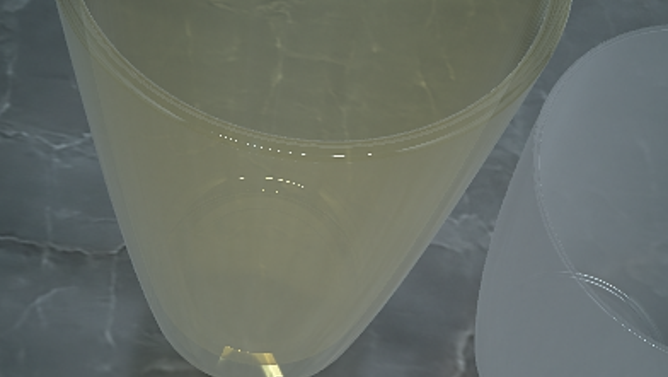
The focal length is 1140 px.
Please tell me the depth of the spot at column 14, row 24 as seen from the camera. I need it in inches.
13.0 in.

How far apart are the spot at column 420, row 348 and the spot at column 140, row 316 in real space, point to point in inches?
2.9 in.

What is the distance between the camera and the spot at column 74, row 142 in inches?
12.4 in.

